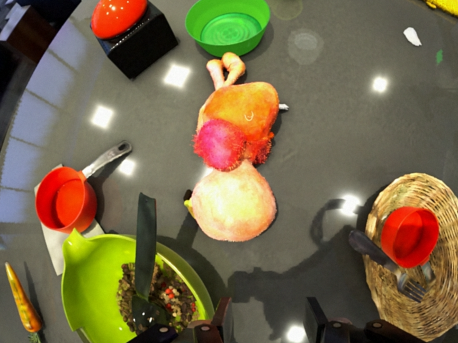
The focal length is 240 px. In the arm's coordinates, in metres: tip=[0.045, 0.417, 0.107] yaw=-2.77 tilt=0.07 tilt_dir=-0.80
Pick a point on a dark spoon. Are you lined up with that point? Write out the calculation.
Dark spoon: at (144, 254)
Where the gripper would land: (266, 263)
Gap right in the picture ≈ -0.110 m
Gap up in the picture ≈ 0.023 m
Picture right, in the arm's axes = (cos(yaw), sin(yaw)) = (cos(-2.77), sin(-2.77)) = (-0.932, -0.363)
Picture up, in the arm's axes = (-sin(yaw), cos(yaw)) = (0.363, -0.932)
Move = gap right * picture right + gap up * picture up = -0.110 * (-0.932, -0.363) + 0.023 * (0.363, -0.932) = (0.111, 0.018) m
Target = tip + move = (0.045, 0.417) + (0.111, 0.018) = (0.156, 0.435) m
Length of the move = sqrt(0.111^2 + 0.018^2) = 0.112 m
Lined up (within 0.02 m)? 0.112 >= 0.02, so no
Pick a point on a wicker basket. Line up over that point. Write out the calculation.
Wicker basket: at (397, 187)
Where the gripper would land: (266, 263)
Gap right in the picture ≈ 0.146 m
Gap up in the picture ≈ 0.085 m
Picture right, in the arm's axes = (cos(yaw), sin(yaw)) = (cos(-2.77), sin(-2.77)) = (-0.932, -0.363)
Picture up, in the arm's axes = (-sin(yaw), cos(yaw)) = (0.363, -0.932)
Move = gap right * picture right + gap up * picture up = 0.146 * (-0.932, -0.363) + 0.085 * (0.363, -0.932) = (-0.105, -0.132) m
Target = tip + move = (0.045, 0.417) + (-0.105, -0.132) = (-0.060, 0.285) m
Length of the move = sqrt((-0.105)^2 + (-0.132)^2) = 0.169 m
Lined up to begin with (within 0.02 m)? 0.169 >= 0.02, so no
